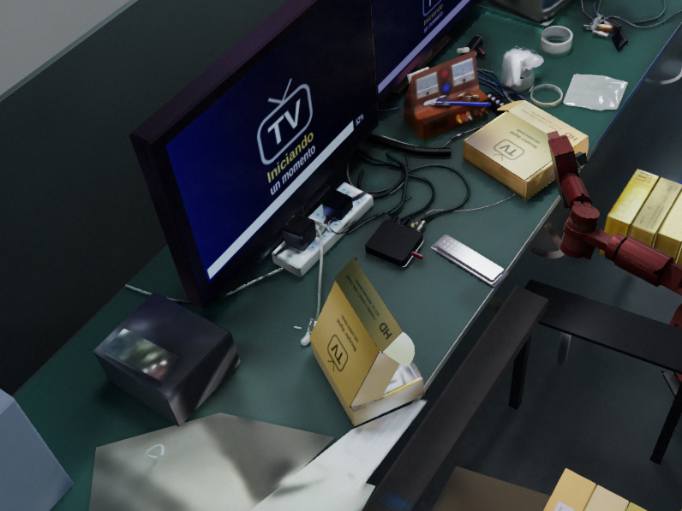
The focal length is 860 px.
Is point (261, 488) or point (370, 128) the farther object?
point (370, 128)

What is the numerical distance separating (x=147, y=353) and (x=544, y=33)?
1505mm

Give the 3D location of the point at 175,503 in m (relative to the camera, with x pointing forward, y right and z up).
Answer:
(1.679, -0.323, -0.485)

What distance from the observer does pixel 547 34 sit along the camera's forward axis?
253.1cm

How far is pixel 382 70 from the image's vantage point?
2.252 meters

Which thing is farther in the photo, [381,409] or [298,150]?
[298,150]

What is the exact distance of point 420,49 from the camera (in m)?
2.387

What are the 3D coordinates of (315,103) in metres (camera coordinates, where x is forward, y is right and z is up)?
(1.948, -0.057, 0.345)

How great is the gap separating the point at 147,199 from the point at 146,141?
484mm

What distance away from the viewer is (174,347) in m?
1.784

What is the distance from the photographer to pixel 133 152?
190.2cm

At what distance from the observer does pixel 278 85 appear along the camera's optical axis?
70.63 inches

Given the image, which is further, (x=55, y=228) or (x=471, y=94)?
(x=471, y=94)

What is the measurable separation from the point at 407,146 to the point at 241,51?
696 mm

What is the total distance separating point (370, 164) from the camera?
7.423 feet

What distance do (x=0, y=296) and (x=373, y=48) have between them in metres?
1.017

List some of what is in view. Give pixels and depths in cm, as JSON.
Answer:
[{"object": "grey remote control", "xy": [490, 272], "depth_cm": 197.2}, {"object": "monitor", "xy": [242, 194], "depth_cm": 184.3}, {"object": "open yellow box", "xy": [354, 337], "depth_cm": 169.4}, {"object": "dark purple box", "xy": [210, 363], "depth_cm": 178.0}]

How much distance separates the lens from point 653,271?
1.681 metres
